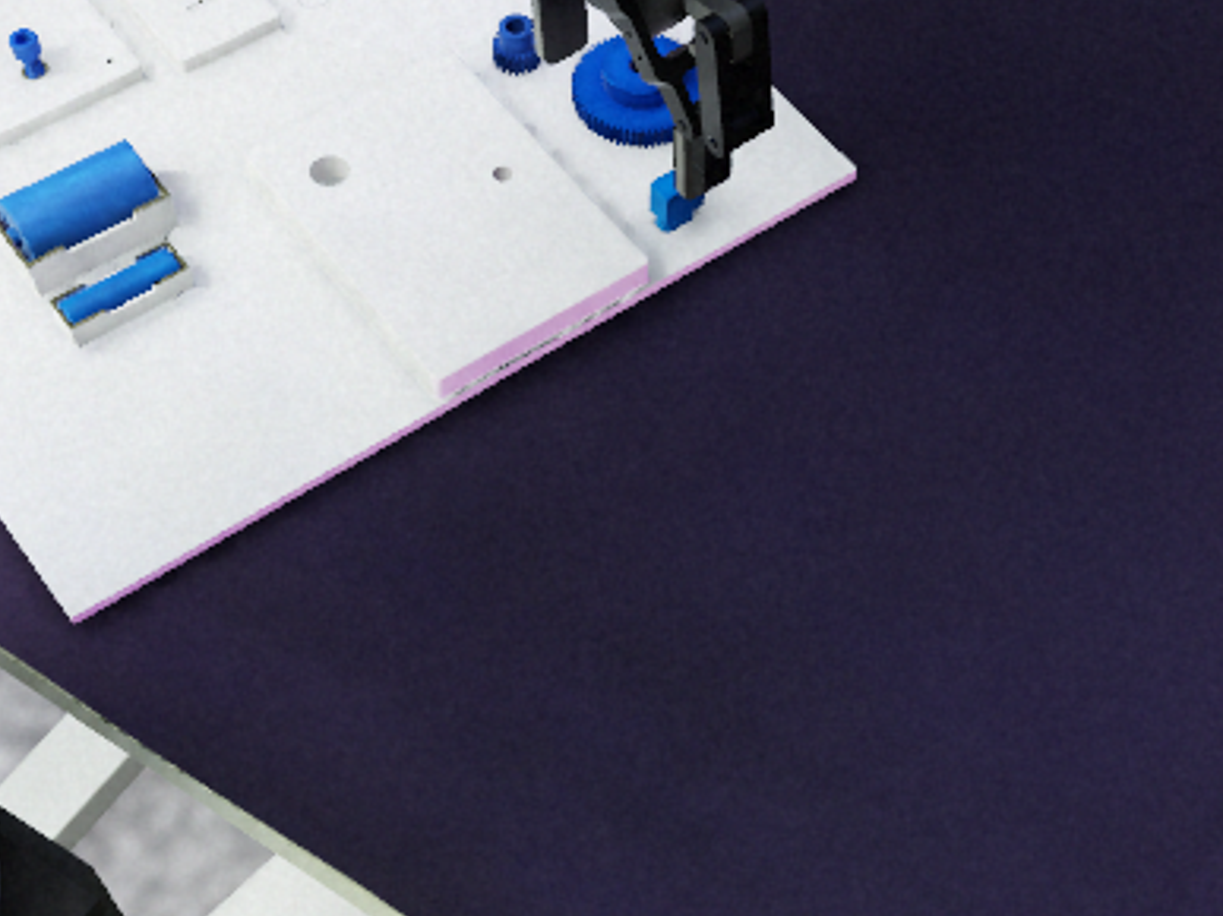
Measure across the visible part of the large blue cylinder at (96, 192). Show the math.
True size ≈ 6.2 cm
Endpoints: (10, 236), (147, 167)
Size in the image = √((147 - 10)² + (236 - 167)²) = 153 px
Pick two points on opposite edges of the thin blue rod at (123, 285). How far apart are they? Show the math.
True size ≈ 5.0 cm
Endpoints: (64, 315), (176, 260)
Size in the image = √((176 - 64)² + (315 - 260)²) = 125 px
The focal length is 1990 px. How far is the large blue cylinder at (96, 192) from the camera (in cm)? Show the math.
Distance from the camera = focal length · true size / size in the image = 1990 · 6.2 / 153 = 80.6 cm
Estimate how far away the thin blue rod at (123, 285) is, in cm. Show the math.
Distance from the camera = focal length · true size / size in the image = 1990 · 5.0 / 125 = 79.6 cm
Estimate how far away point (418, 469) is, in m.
0.795
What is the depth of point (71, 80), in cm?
87.0
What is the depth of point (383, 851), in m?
0.712
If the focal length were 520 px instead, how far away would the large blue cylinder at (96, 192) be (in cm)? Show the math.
Distance from the camera = focal length · true size / size in the image = 520 · 6.2 / 153 = 21.1 cm
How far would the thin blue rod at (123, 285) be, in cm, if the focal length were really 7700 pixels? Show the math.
Distance from the camera = focal length · true size / size in the image = 7700 · 5.0 / 125 = 308.0 cm
